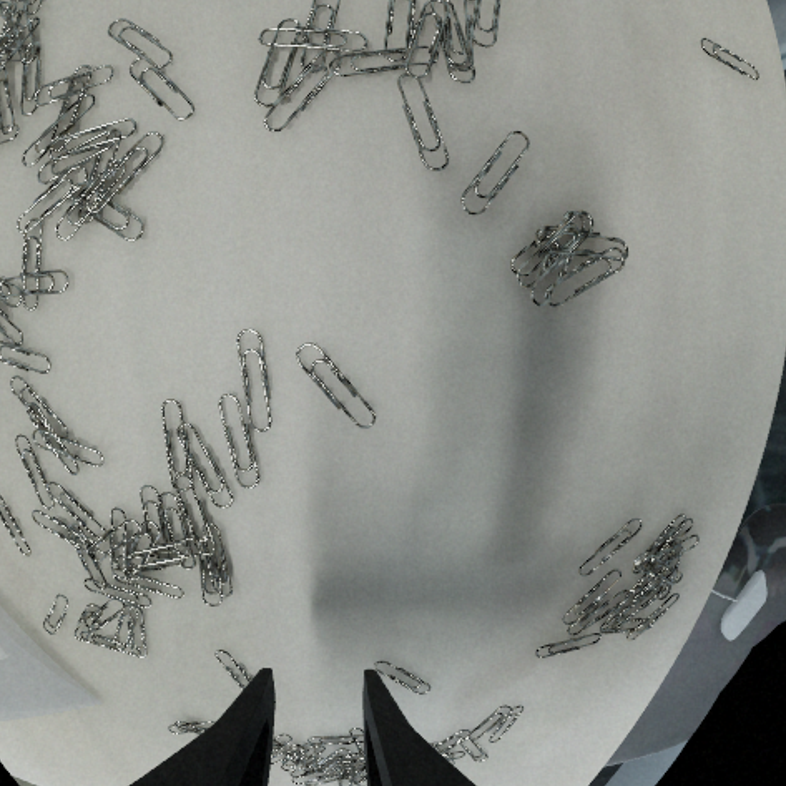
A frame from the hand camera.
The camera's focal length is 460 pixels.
(1) How far is it, along the gripper's heading, from the fingertips to pixel (614, 250)?
Solution: 0.019 metres
(2) How far must the end effector travel sideways and vertically to aim directly at pixel (138, 554)?
Solution: 0.062 metres to the left; 0.024 metres up
(3) To reach pixel (218, 582), how far do I go left or right, up or down, forward or back?
Solution: 0.034 metres to the left; 0.015 metres up; 0.029 metres forward
(4) Determine the lateral and vertical displacement of the end effector required to align it with pixel (614, 250) in the gripper frame.
Solution: 0.080 metres to the right; 0.122 metres up
(5) Looking down the gripper's axis, how far ahead of the tips is pixel (138, 554)?
Solution: 0.031 metres
